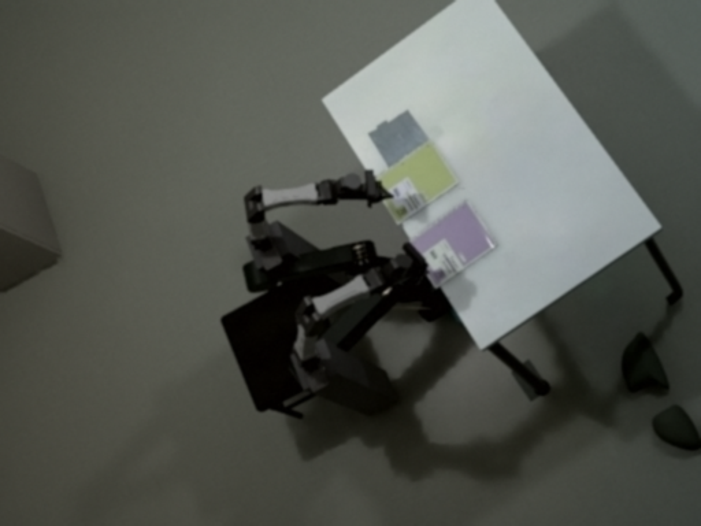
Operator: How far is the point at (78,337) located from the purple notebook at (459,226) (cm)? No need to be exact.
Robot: 213
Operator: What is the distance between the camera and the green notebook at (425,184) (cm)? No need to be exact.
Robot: 451
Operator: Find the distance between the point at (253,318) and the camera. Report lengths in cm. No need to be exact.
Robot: 495
